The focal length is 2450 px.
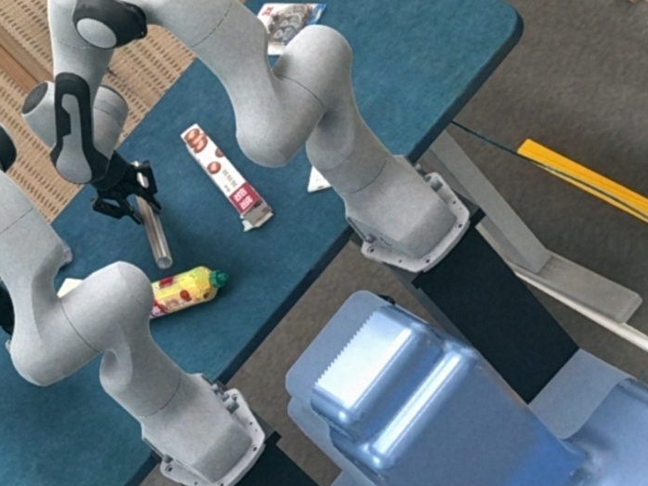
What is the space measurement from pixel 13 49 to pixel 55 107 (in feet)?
4.142

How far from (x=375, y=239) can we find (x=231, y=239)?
39.5 centimetres

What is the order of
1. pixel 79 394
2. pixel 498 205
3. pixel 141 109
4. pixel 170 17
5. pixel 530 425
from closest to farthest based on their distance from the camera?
1. pixel 170 17
2. pixel 530 425
3. pixel 79 394
4. pixel 498 205
5. pixel 141 109

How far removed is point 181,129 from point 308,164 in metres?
0.386

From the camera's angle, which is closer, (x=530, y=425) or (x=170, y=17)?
(x=170, y=17)

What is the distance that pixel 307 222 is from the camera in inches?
170.40

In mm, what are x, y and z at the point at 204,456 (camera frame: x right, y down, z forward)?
(-195, 348, 3992)

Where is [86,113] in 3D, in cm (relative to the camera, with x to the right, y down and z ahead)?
(-39.3, -21.3, 406.8)

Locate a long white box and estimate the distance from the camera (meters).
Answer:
(192,137), 4.599 meters

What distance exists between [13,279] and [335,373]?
1.795 ft

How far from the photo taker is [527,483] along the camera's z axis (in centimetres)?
412.3

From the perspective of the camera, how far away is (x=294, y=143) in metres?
3.910

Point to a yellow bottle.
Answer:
(170, 297)

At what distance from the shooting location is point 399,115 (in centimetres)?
436.2

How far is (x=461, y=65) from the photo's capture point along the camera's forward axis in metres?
4.350

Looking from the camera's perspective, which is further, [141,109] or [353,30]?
[141,109]

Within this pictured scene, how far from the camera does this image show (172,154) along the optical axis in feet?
15.357

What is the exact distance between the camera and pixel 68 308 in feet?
12.713

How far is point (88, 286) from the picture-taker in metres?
3.876
